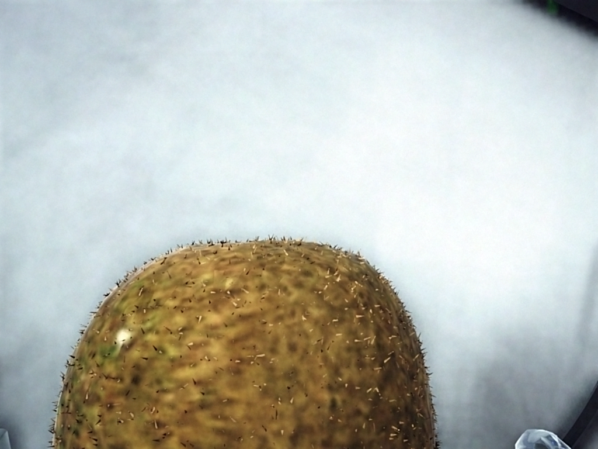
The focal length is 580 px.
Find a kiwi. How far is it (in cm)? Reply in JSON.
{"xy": [308, 323], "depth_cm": 7.0}
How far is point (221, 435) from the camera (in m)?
0.065
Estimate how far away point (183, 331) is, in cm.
7.0
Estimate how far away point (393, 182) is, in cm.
12.4
